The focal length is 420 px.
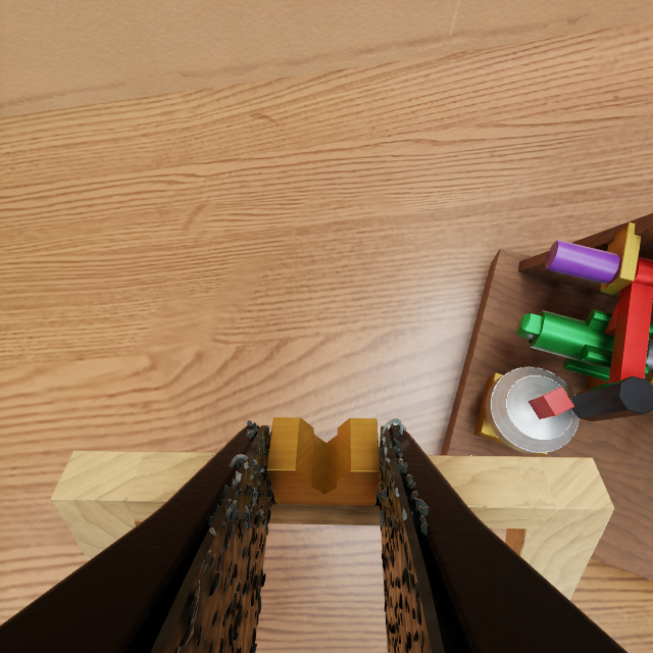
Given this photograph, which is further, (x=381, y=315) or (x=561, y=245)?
(x=381, y=315)

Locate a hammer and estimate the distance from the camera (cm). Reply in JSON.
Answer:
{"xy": [613, 402], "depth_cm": 17.1}

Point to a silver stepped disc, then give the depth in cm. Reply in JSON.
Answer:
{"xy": [515, 405], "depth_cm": 21.3}

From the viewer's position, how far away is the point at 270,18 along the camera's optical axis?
12.97 inches

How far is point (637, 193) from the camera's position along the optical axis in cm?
31.7

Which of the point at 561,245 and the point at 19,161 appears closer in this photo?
the point at 561,245

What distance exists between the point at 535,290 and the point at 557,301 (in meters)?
0.015

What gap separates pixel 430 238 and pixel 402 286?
0.146 feet

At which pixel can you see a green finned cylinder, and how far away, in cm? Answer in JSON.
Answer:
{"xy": [590, 349], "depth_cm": 19.5}

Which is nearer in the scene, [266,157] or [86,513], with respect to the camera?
[86,513]

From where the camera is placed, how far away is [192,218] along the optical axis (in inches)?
13.45

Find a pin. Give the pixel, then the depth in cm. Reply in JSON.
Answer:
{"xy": [566, 261], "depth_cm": 18.8}

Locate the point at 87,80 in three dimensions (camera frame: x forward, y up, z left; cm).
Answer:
(36.4, 21.2, 20.6)

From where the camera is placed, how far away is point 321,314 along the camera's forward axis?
0.308 m

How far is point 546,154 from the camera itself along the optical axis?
333mm

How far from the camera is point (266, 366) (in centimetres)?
29.9

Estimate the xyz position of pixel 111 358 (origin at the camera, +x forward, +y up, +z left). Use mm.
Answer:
(311, -24, 157)

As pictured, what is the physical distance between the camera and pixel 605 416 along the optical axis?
0.608ft

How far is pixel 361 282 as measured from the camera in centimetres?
31.3

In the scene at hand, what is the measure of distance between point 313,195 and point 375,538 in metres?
0.251

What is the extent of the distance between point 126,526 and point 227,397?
7.43 inches
